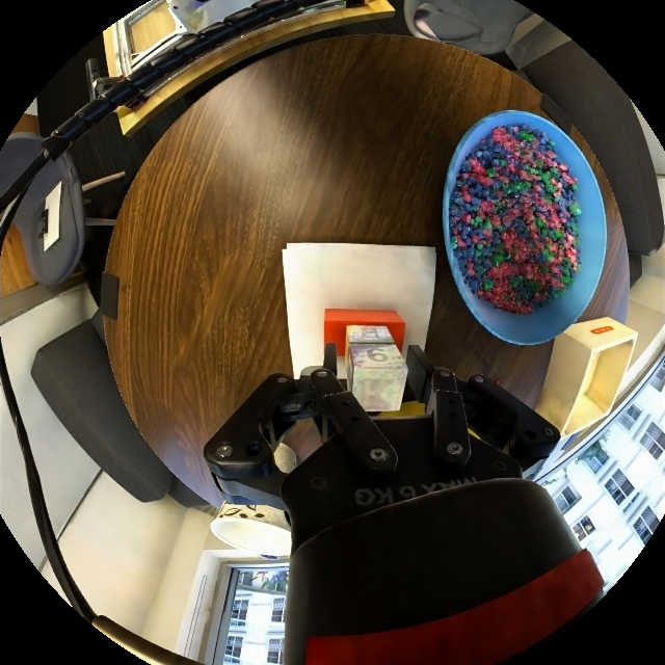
the chair at (63, 265) vs the blue bowl at (553, 316) closest - the blue bowl
pixel (296, 56) vs the light wooden box at (586, 383) closest - pixel (296, 56)
pixel (617, 295) vs pixel (303, 72) closest - pixel (303, 72)
